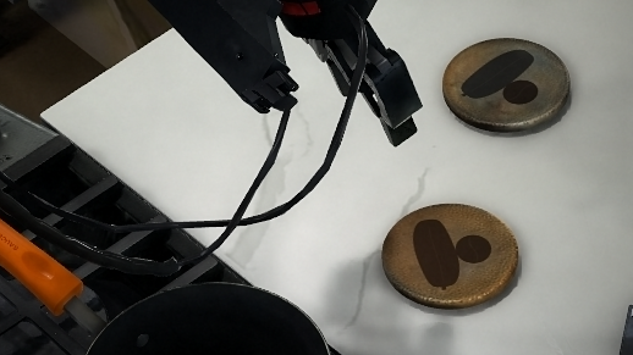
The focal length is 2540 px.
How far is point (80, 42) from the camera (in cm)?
325.6
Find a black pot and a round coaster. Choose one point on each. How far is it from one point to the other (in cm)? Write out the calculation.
Black pot: at (172, 353), depth ≈ 175.8 cm
Round coaster: at (453, 276), depth ≈ 189.1 cm
Offset in the image plane ≈ 21.2 cm
Depth offset = 189.1 − 175.8 = 13.3 cm
Total distance = √(offset in the image plane² + depth offset²) = √(21.2² + 13.3²) = 25.0 cm
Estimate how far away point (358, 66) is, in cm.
166.7
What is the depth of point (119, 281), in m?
1.976
